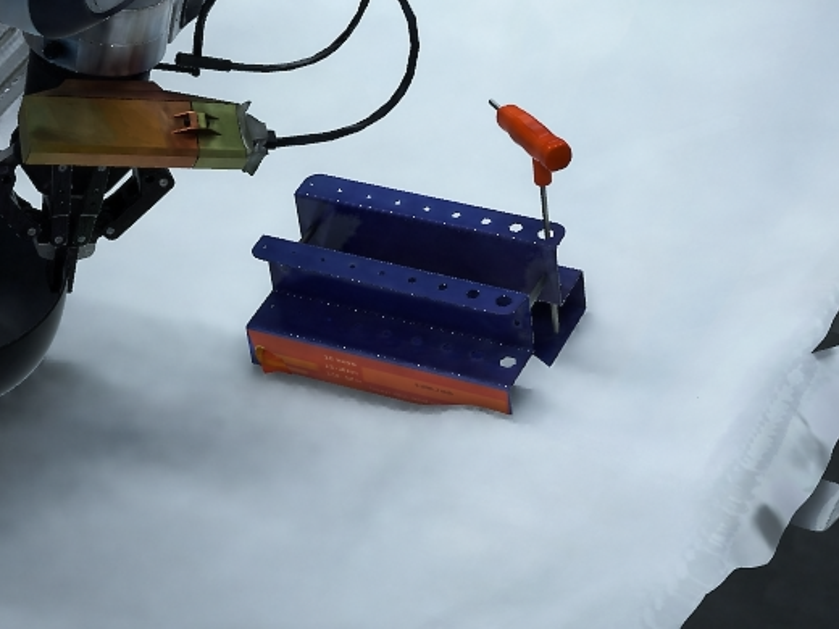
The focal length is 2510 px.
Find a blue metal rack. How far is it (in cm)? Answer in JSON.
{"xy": [415, 339], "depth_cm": 166.4}
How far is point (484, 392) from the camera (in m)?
1.58
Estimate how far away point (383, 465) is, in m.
1.57
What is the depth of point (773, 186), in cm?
175.5
